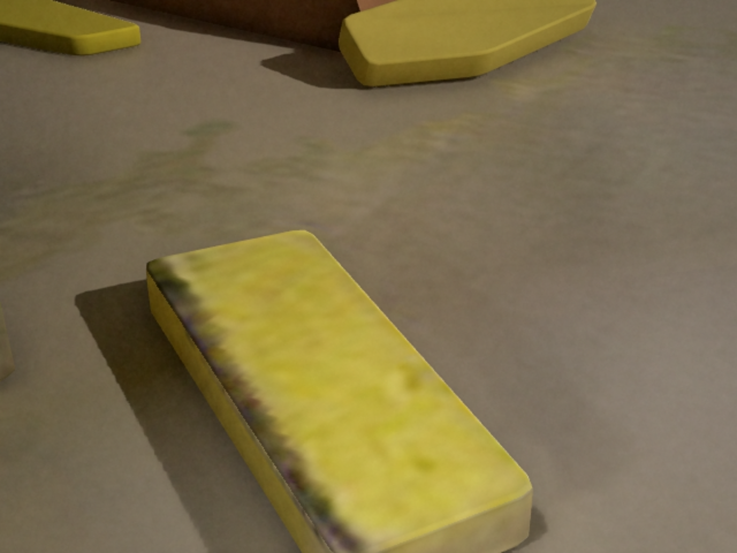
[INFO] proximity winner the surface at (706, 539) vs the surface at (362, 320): The surface at (706, 539)
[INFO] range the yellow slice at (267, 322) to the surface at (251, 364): 15 mm
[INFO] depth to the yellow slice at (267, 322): 242 mm
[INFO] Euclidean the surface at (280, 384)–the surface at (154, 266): 54 mm
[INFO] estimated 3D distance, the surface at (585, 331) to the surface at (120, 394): 105 mm
